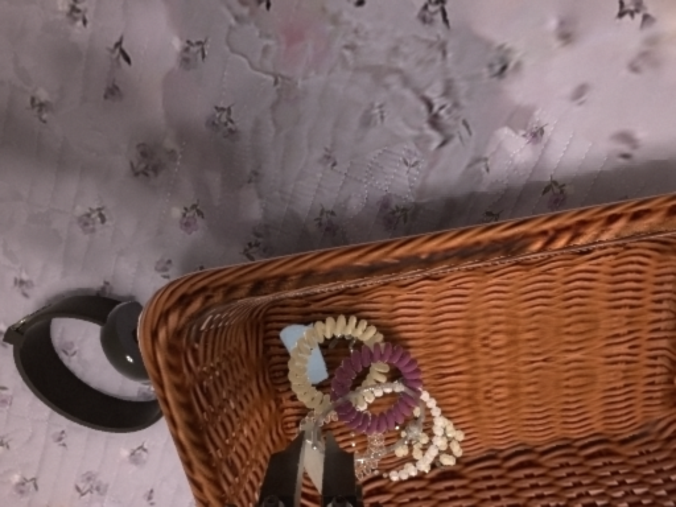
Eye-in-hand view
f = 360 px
distance from camera to the cream coil hair tie at pixel 320,330 - 18.1 centimetres
the purple coil hair tie at pixel 402,358 depth (from camera) - 18.4 centimetres
viewer distance to the thin silver bracelet at pixel 412,435 - 19.6 centimetres
Distance (the thin silver bracelet at pixel 412,435, the cream coil hair tie at pixel 320,330) - 7.8 centimetres
camera range to the black wristwatch at pixel 33,353 - 18.9 centimetres
depth of point 610,420 - 22.4 centimetres
range to the white bead bracelet at pixel 439,429 - 20.7 centimetres
point 172,390 camera depth - 14.9 centimetres
